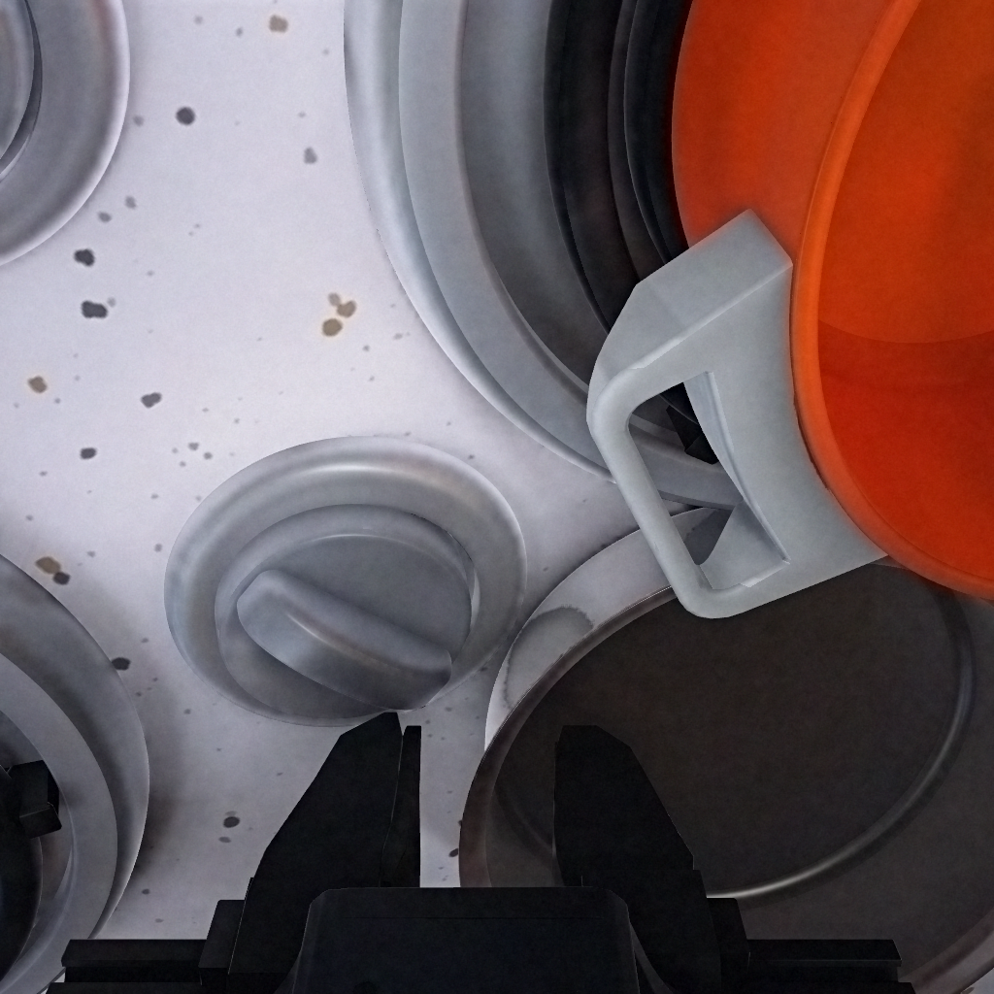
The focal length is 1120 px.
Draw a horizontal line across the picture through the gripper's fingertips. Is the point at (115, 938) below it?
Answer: yes
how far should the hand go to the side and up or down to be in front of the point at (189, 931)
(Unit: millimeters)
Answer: left 56 millimetres; down 52 millimetres
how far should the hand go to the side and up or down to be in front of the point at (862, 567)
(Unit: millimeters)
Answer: right 62 millimetres; up 24 millimetres
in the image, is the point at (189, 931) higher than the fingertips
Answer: no
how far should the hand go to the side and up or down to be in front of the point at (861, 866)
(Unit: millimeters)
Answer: right 70 millimetres; down 38 millimetres
